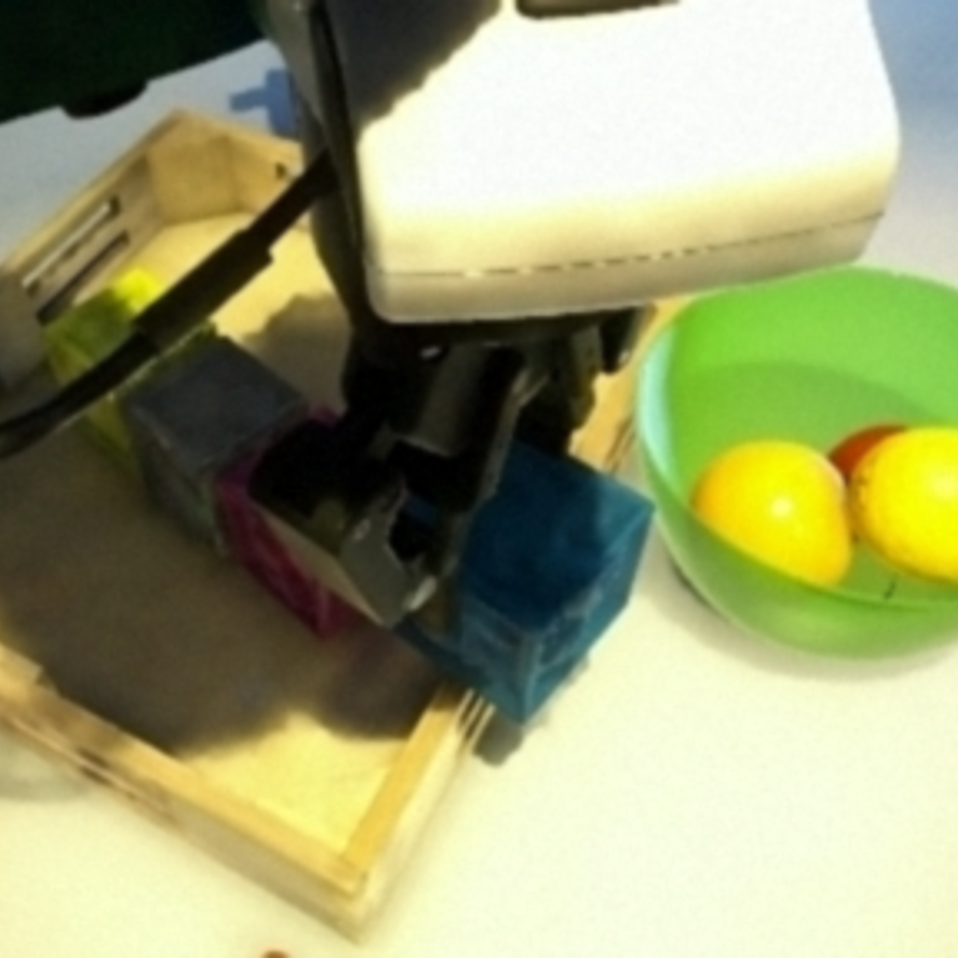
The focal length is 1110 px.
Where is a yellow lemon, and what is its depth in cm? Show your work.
Location: (923, 493)
Edges: (946, 429), (946, 584)
Size in pixels = 584 - 429 = 155 px
Real size ≈ 5.1 cm
Distance = focal length * real size / size in pixels = 1110 * 5.1 / 155 = 36.5 cm
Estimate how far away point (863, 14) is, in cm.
12.9
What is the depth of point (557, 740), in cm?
39.7
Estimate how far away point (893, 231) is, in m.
0.552
